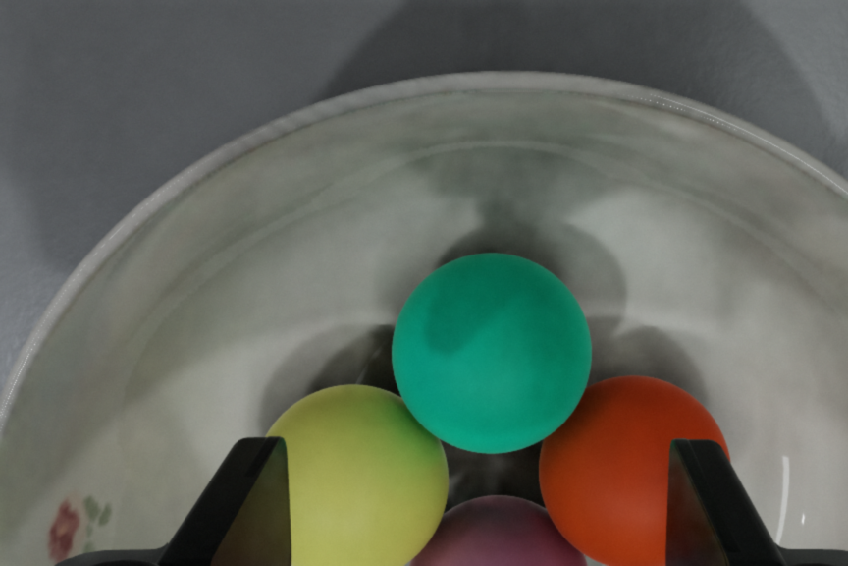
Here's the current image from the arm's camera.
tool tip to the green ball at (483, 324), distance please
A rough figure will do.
0.05 m.
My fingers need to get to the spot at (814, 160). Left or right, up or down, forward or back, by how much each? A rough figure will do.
0.05 m to the right, 0.05 m up and 0.02 m forward.
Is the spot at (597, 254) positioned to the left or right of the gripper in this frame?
Right.
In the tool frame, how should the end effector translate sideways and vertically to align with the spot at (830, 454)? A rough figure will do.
0.07 m to the right and 0.02 m down.
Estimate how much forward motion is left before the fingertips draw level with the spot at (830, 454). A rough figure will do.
0.06 m.
